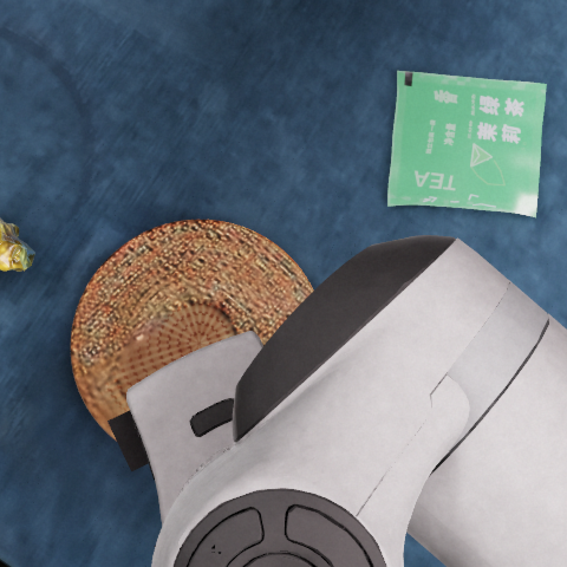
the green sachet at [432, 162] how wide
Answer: 9.6 cm
